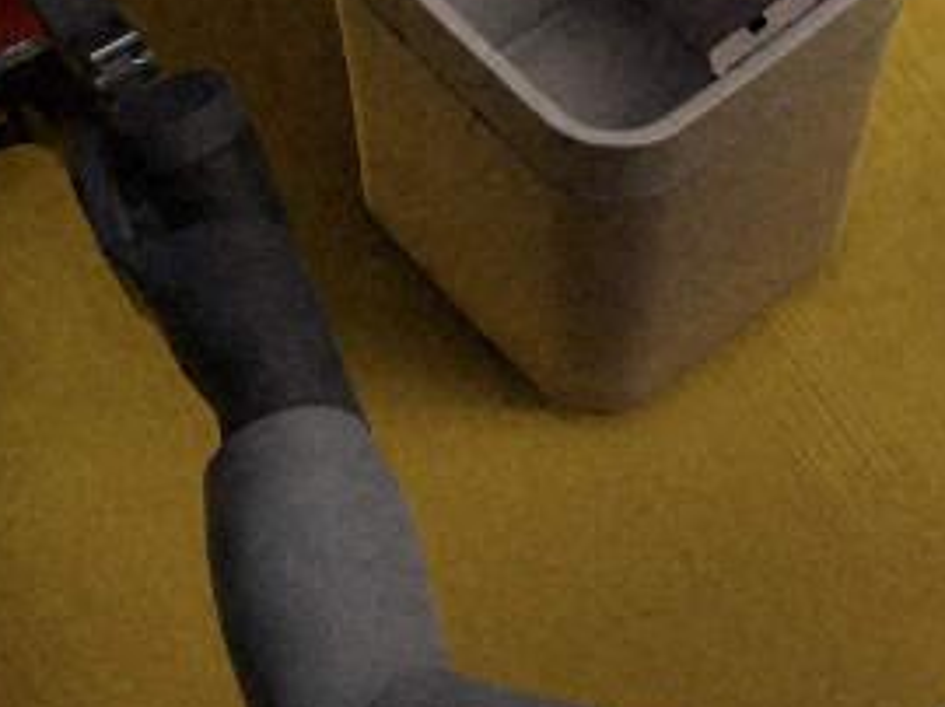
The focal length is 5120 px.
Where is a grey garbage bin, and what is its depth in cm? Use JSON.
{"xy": [684, 134], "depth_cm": 227.7}
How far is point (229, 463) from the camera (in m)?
2.141
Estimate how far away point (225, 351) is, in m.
2.180
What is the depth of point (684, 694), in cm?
246.4
